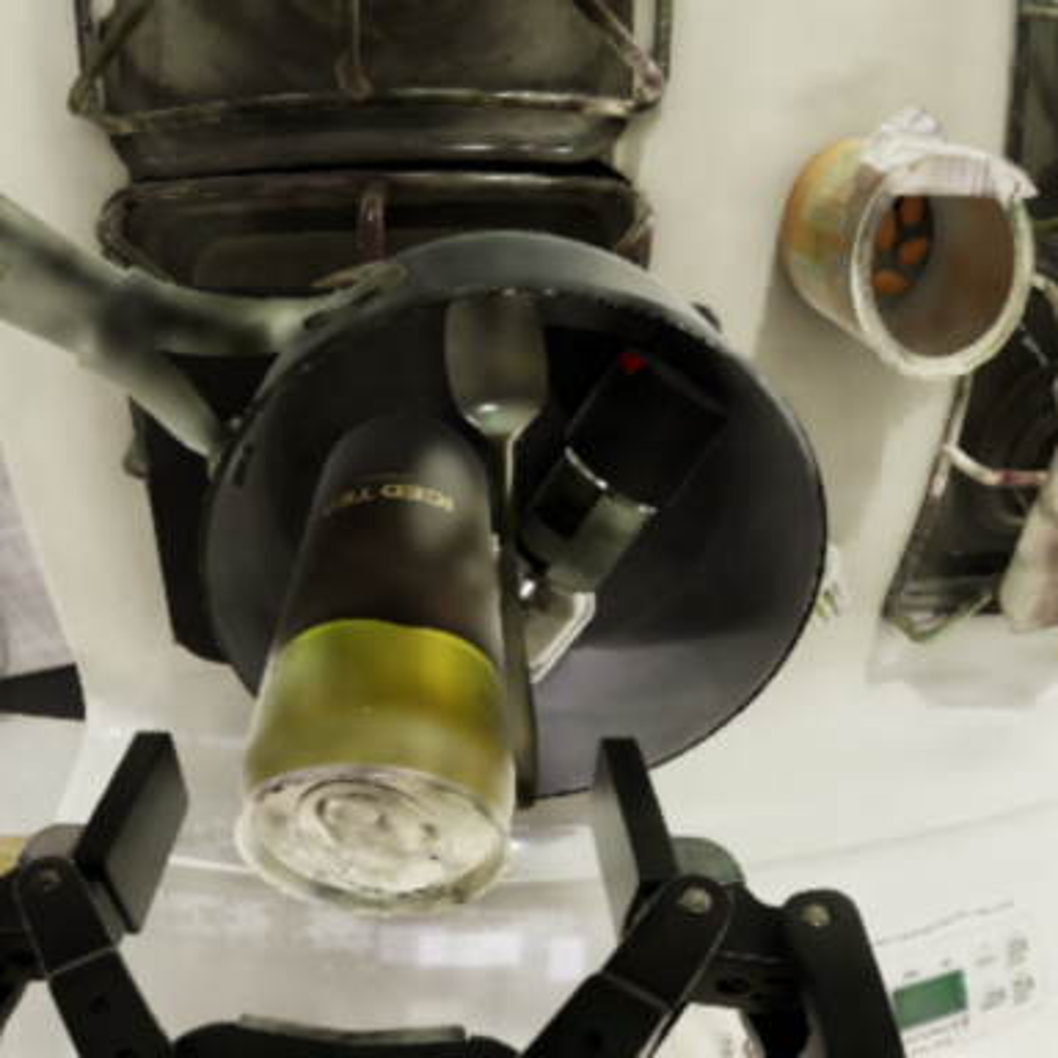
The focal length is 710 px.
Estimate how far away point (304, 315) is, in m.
0.148
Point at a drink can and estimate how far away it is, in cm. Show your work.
Pixel: (384, 557)
Edge pixels: (267, 659), (503, 670)
Size in pixels = √((503 − 267)² + (670 − 659)²) = 236 px
True size ≈ 5.1 cm
Depth = focal length × true size ÷ size in pixels = 710 × 5.1 ÷ 236 = 15.3 cm
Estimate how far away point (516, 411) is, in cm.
22.4
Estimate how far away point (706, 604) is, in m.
0.234
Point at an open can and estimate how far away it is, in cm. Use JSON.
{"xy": [847, 177], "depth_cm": 20.1}
